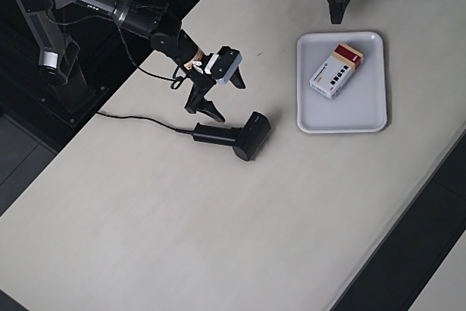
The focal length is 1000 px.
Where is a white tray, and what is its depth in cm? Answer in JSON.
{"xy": [336, 114], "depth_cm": 221.8}
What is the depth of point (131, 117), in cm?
228.4
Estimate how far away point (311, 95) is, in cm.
225.0
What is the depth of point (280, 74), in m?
2.292
